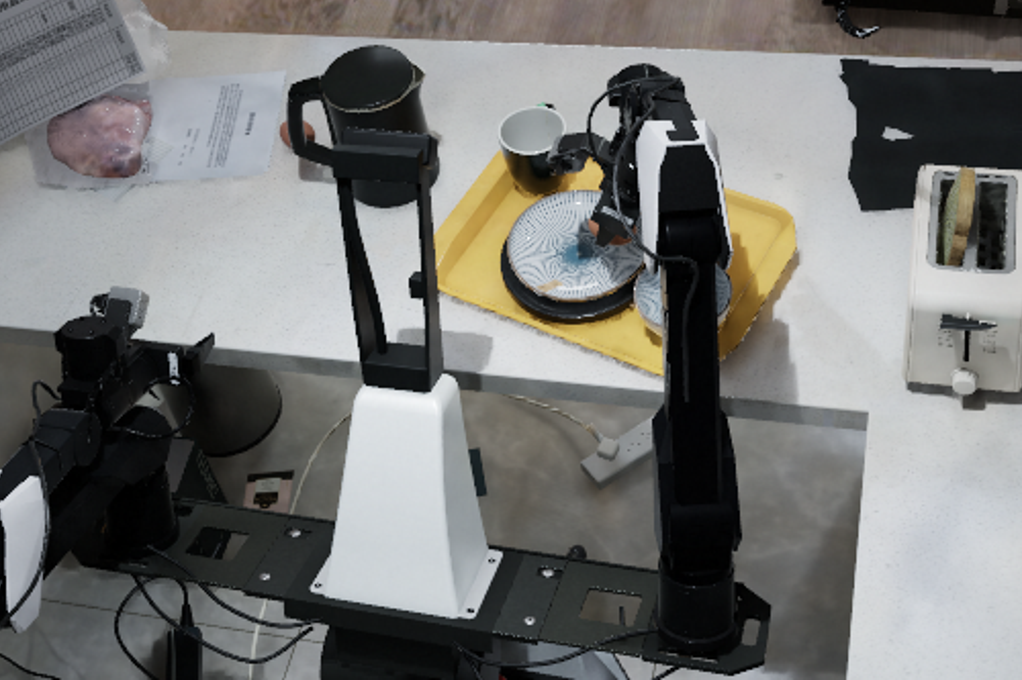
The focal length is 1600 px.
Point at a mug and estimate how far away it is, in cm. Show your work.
Location: (530, 141)
Edge pixels: (528, 108), (543, 195)
Span in pixels = √((543 − 528)² + (195 − 108)²) = 88 px
True span ≈ 11.7 cm
Distance from the camera = focal length × true span ÷ span in pixels = 1600 × 11.7 ÷ 88 = 212.7 cm
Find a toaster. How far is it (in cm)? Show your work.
Location: (980, 323)
Edge pixels: (961, 393), (979, 167)
Span in pixels = √((979 − 961)² + (393 − 167)²) = 227 px
True span ≈ 25.8 cm
Distance from the camera = focal length × true span ÷ span in pixels = 1600 × 25.8 ÷ 227 = 181.9 cm
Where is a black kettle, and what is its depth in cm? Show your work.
Location: (370, 90)
Edge pixels: (290, 139), (425, 76)
Span in pixels = √((425 − 290)² + (139 − 76)²) = 149 px
True span ≈ 20.5 cm
Distance from the camera = focal length × true span ÷ span in pixels = 1600 × 20.5 ÷ 149 = 220.1 cm
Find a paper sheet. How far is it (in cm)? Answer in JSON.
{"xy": [37, 43], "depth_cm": 237.3}
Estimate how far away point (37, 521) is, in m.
1.600
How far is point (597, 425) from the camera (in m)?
2.872
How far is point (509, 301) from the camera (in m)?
2.007
